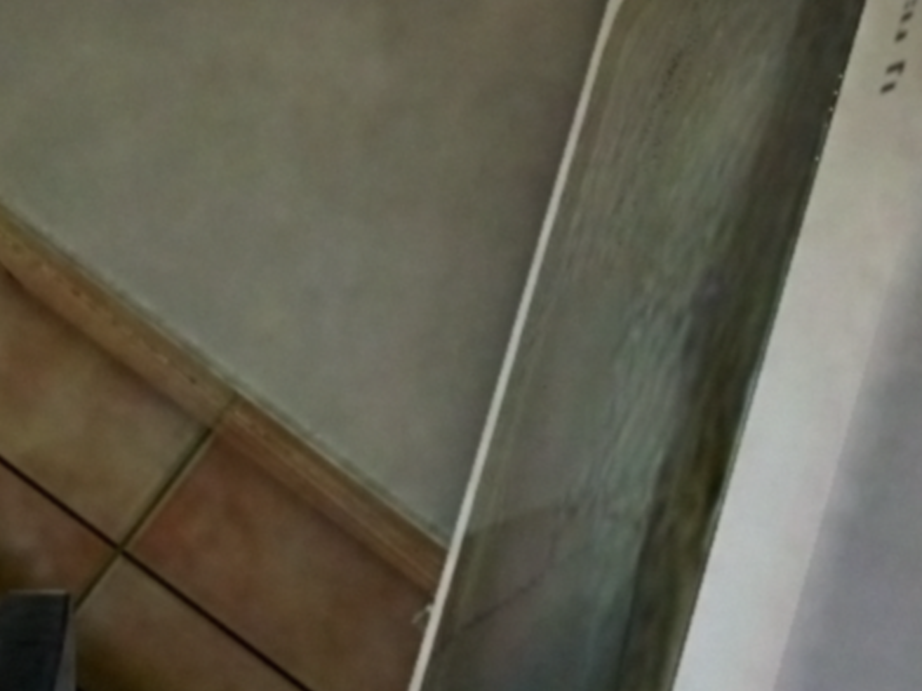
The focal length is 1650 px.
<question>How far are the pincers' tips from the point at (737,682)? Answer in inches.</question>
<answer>About 3.1 inches.</answer>
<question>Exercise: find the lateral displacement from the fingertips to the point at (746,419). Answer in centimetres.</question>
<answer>5.4 centimetres to the right.</answer>
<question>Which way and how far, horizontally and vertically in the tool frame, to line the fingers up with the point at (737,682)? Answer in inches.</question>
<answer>1.8 inches to the right, 1.4 inches down.</answer>
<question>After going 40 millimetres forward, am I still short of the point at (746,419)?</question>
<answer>Yes.</answer>
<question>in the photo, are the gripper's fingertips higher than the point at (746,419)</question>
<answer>No.</answer>
